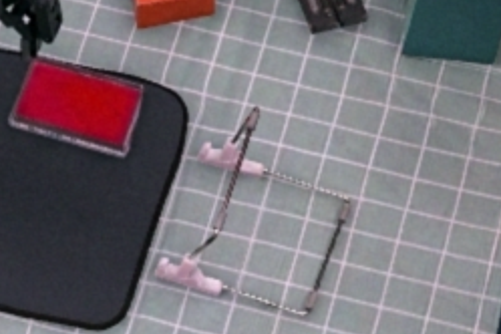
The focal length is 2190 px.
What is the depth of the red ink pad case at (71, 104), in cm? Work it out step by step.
True size ~ 12.8 cm
Endpoints: (20, 89), (136, 123)
Size in the image = sqrt((136 - 20)**2 + (123 - 89)**2) = 121 px
Distance = focal length * true size / size in the image = 2190 * 12.8 / 121 = 231.7 cm
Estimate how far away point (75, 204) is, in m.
2.236
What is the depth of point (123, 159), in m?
2.258
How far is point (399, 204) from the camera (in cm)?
222.4
